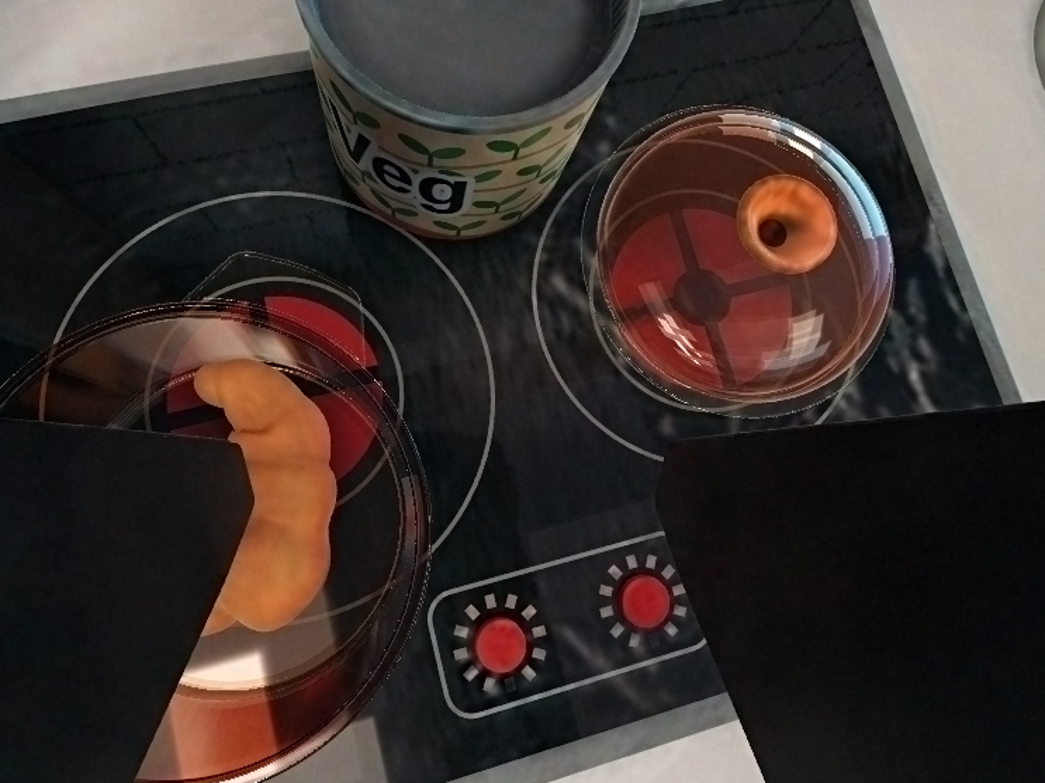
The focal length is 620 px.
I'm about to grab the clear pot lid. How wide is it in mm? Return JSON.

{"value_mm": 80}

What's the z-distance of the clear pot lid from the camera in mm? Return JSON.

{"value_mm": 152}

